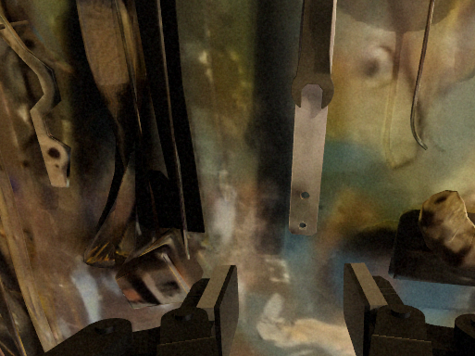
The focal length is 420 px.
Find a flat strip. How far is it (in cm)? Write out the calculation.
Location: (302, 178)
Edges: (292, 158), (323, 160)
Size in the image = sqrt((323 - 292)^2 + (160 - 158)^2) = 31 px
Physical size ≈ 2.1 cm
Distance from the camera = focal length * physical size / size in the image = 420 * 2.1 / 31 = 28.5 cm
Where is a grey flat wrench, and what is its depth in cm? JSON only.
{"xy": [311, 60], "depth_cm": 25.7}
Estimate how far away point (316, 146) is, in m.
0.291
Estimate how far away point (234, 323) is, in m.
0.147
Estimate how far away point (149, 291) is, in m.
0.344
